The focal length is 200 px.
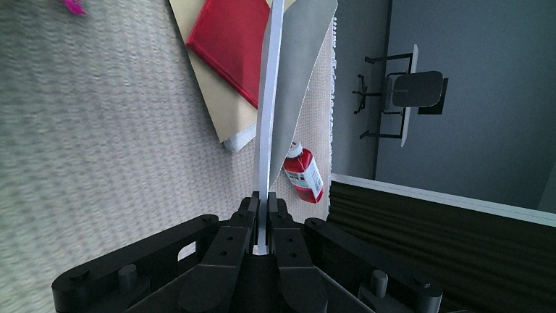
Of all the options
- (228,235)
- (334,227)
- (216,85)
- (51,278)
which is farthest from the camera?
(216,85)

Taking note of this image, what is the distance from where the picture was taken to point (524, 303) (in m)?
0.530

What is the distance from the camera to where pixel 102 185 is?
19.9 centimetres

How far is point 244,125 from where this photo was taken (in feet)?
1.064

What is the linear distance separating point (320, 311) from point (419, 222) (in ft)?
2.828

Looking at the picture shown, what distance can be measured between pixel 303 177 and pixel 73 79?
37.3 centimetres

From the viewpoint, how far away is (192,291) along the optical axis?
5.1 centimetres

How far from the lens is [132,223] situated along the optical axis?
0.225 meters

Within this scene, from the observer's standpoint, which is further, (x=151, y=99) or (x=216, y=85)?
(x=216, y=85)

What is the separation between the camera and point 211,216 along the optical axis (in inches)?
4.02

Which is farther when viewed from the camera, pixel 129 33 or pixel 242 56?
pixel 242 56

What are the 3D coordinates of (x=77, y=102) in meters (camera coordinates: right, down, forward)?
(-0.179, -0.048, 0.178)

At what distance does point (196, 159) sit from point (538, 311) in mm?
915

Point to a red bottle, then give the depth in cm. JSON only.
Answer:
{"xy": [302, 169], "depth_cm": 42.5}

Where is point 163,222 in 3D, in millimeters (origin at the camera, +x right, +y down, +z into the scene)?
(-146, 83, 253)

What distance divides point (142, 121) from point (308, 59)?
0.194m

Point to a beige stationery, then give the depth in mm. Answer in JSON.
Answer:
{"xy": [237, 119], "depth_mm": 311}

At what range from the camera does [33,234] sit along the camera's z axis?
6.56 inches

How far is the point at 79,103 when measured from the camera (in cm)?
17.9
